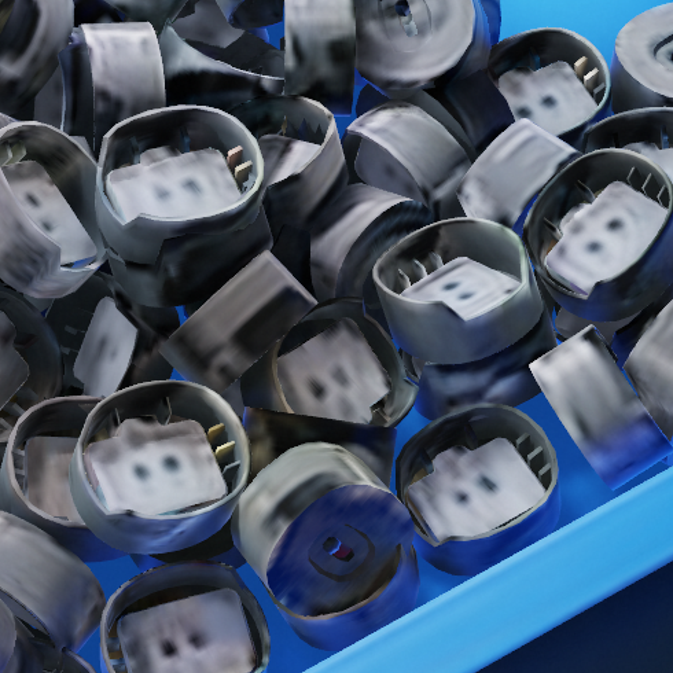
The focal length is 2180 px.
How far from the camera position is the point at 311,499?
1.125 ft

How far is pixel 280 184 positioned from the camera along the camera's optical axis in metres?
0.377

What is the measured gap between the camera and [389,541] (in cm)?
35.7

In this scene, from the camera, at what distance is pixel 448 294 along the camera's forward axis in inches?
14.98

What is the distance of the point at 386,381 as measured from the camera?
1.242 feet

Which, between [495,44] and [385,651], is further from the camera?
[495,44]

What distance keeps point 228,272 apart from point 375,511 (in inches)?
1.91

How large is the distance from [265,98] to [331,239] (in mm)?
32

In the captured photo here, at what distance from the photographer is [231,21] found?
0.406 m

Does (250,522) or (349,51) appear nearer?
(250,522)

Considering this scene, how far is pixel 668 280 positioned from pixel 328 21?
76mm

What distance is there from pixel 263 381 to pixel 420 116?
0.214 feet

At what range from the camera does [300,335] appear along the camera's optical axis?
14.85 inches

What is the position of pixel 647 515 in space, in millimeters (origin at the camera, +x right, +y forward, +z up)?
(49, 346, -28)

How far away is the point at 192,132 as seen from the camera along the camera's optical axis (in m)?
0.377

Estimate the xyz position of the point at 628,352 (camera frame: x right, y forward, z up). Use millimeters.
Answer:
(52, 387, -3)

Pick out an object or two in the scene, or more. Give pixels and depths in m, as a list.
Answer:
- round housing (175, 436): 0.362 m

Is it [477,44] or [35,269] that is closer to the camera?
[35,269]
